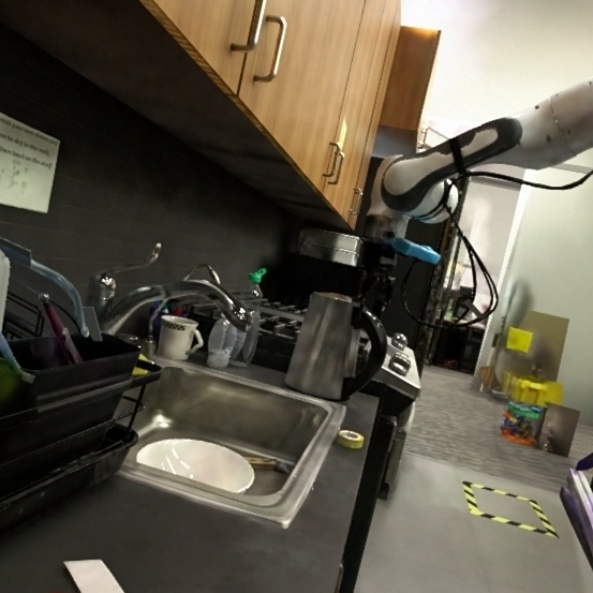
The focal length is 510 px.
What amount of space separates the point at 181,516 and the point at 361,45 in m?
1.612

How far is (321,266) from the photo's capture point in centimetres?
210.9

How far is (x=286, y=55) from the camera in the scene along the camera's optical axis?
0.979 m

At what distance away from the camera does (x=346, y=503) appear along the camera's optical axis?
24.45 inches

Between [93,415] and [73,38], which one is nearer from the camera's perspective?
[93,415]

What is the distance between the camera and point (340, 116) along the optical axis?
161.6 cm

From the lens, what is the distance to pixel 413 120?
2608 millimetres

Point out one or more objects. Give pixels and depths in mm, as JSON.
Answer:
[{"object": "tap spout", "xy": [119, 316], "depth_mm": 843}, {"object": "cabinet door", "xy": [376, 73], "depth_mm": 2165}, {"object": "silver kettle", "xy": [329, 345], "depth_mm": 1085}, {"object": "black dish rack", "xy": [44, 492], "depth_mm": 429}]

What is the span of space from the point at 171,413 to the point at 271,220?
127.3cm

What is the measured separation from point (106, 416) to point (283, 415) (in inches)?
23.36

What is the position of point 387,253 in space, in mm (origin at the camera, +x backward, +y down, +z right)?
(-1059, -89, 189)

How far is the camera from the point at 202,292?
0.786m

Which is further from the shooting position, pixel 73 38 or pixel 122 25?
pixel 73 38

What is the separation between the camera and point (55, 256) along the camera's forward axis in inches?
36.32

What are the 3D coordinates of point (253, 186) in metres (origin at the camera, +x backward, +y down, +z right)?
(-1.822, -0.391, -0.152)

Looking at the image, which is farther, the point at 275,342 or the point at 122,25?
the point at 275,342

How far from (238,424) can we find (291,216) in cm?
160.9

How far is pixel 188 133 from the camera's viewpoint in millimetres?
1173
